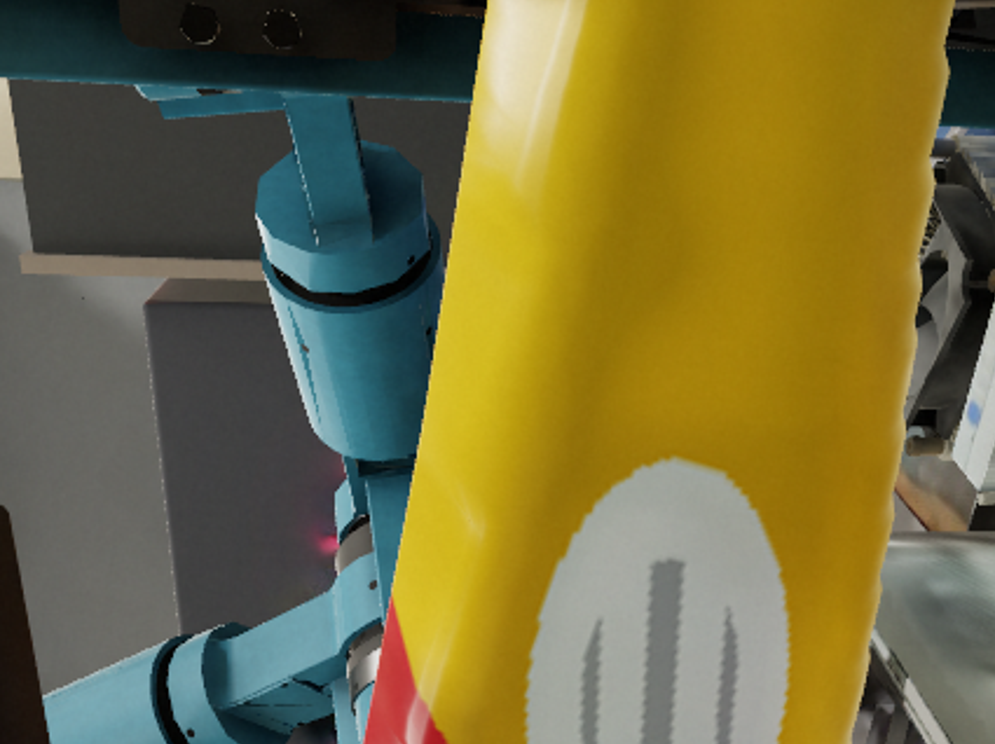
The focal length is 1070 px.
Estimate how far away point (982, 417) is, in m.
0.32
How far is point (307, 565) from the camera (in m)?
0.97
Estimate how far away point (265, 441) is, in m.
0.92
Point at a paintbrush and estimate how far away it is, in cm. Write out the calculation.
Position in the image: (663, 553)
Edge pixels: (423, 422), (891, 493)
Apparent size = sqrt((891 - 423)^2 + (493 - 422)^2) = 473 px
Real size: about 2.7 cm
Depth = focal length * real size / apparent size = 1070 * 2.7 / 473 = 6.1 cm
